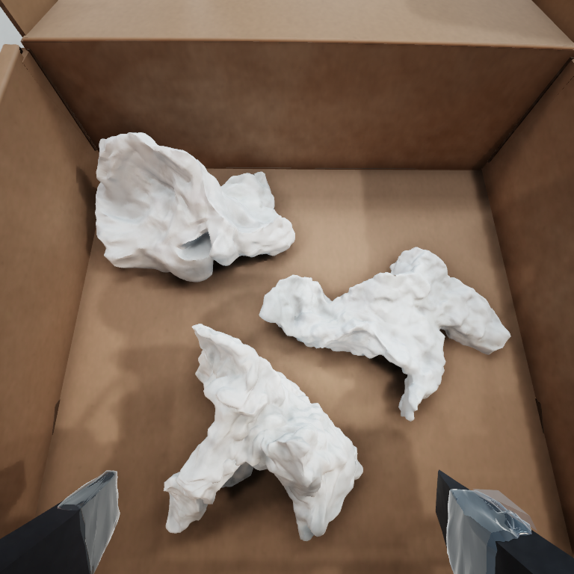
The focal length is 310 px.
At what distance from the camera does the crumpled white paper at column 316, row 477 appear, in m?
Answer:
0.085 metres or so.
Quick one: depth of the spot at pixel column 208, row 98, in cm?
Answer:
It's about 12.7 centimetres away.
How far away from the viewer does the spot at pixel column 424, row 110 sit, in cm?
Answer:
Somewhere near 13.2 centimetres.
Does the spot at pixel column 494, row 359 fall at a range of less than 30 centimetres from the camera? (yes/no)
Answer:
yes
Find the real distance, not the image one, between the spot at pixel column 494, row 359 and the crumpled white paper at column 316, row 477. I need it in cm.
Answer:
9.6 centimetres or so.
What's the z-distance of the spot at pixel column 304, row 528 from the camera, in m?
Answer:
Somewhere near 0.099 metres.
